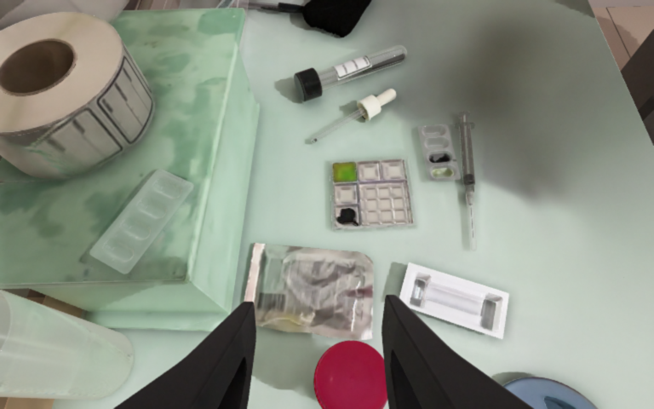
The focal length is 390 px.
how much to move the arm left or right and up or down so it lines up with the translucent cylinder at (34,359)
I need it in centimeters. Round it. -> 16 cm to the left / 9 cm down
How far am I from the dropper at (367,109), measured at the fingertips, in centimeters? Round it. -> 31 cm
Gripper vs pixel (120,112) in the camera picture: move up or move down to point straight at it? -> up
Tell me whether the empty blister pack at (123,239) sits left of the fingers. -> yes
